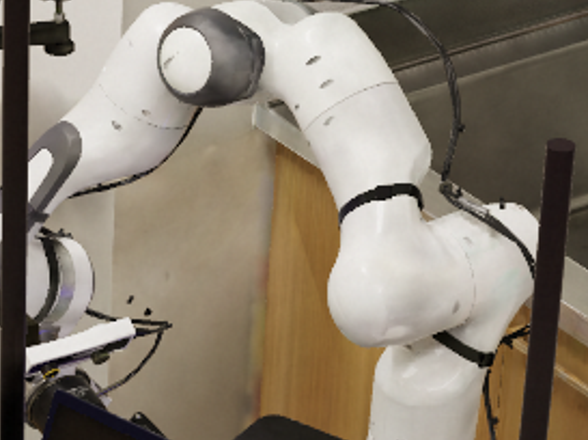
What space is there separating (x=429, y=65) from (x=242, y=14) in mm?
992

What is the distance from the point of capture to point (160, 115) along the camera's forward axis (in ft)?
11.819

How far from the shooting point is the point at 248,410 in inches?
180.64

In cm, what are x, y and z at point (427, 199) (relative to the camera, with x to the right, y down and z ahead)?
(16.3, -2.5, 414.2)

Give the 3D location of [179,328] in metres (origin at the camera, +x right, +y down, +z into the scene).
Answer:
(-0.150, 0.143, 4.440)

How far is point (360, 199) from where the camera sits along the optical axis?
3.408 metres

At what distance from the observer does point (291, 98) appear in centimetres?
347.1

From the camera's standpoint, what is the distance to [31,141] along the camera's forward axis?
440.7 centimetres

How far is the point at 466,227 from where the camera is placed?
11.221ft

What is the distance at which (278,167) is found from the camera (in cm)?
439.3

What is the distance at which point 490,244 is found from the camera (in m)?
3.415

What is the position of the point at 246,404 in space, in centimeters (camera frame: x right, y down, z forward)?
(-6.4, 24.9, 458.0)

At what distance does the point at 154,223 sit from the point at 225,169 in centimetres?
12.0

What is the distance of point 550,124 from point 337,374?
467mm

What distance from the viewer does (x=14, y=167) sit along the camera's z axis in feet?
10.830
